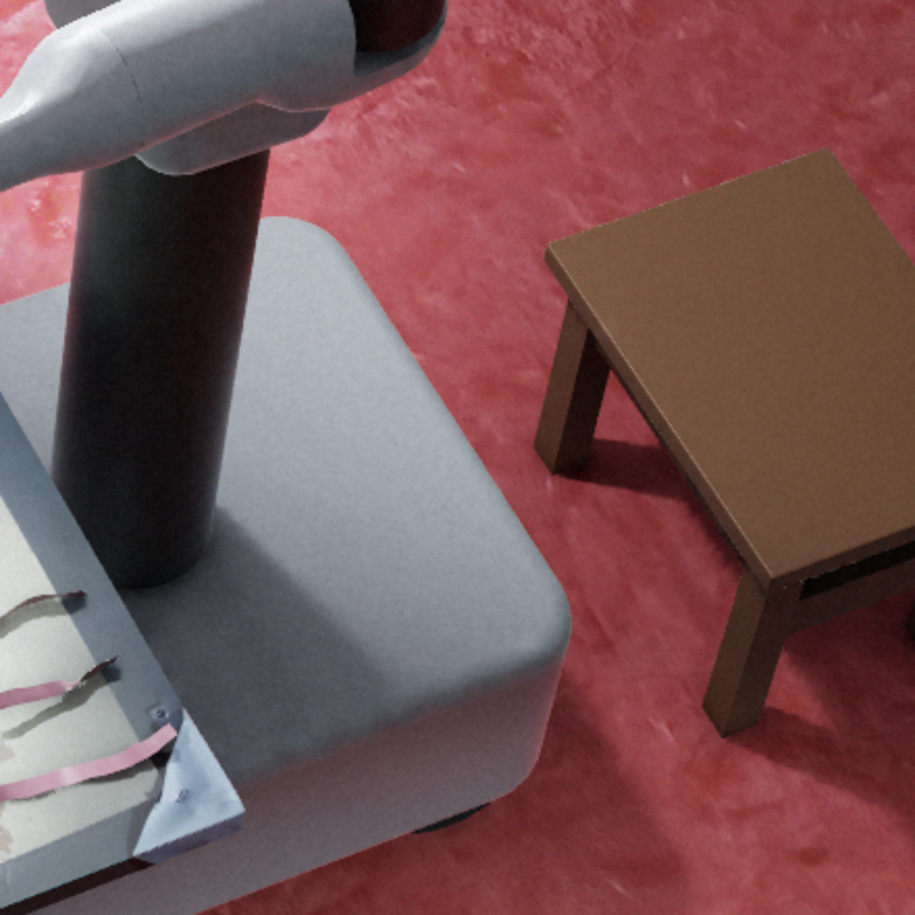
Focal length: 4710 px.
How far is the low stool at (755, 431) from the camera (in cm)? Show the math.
Physical size ≈ 36.5 cm
Edges: (675, 199), (822, 621)
Apparent size = √((822 − 675)² + (621 − 199)²) = 447 px
Depth = focal length × physical size / apparent size = 4710 × 36.5 / 447 = 384.6 cm
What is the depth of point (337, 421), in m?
3.738
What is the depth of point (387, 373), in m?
3.770
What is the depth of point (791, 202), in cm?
388.2
